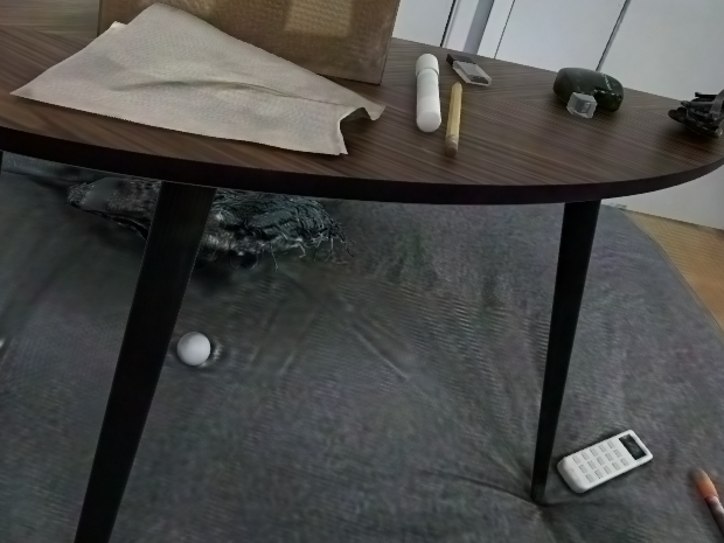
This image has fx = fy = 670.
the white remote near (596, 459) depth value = 89cm.
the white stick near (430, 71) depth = 47cm.
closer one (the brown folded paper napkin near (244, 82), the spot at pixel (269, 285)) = The brown folded paper napkin near (244, 82).
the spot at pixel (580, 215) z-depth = 63cm.
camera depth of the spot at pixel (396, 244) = 121cm.
